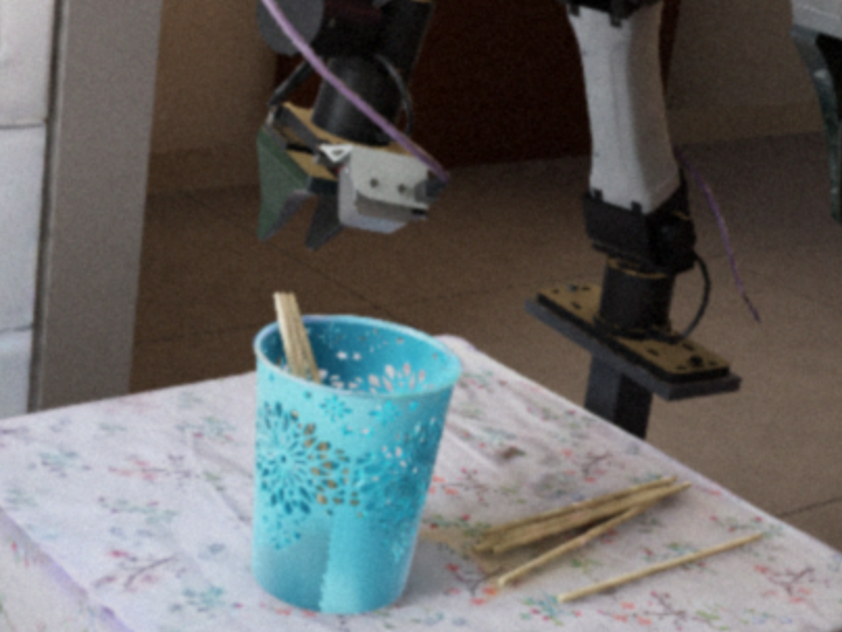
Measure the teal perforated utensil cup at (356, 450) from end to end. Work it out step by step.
Real span: about 19.1 cm
Endpoints: (355, 613), (358, 317)
Span in pixels = sqrt((358 - 355)^2 + (613 - 317)^2) = 296 px
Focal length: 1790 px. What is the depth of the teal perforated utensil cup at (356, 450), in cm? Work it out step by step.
Depth = focal length * real span / span in pixels = 1790 * 19.1 / 296 = 115.5 cm
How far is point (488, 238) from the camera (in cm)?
326.0
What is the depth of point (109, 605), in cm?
108.9
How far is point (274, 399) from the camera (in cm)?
108.7
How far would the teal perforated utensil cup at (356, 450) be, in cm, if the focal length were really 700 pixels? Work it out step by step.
Depth = focal length * real span / span in pixels = 700 * 19.1 / 296 = 45.2 cm
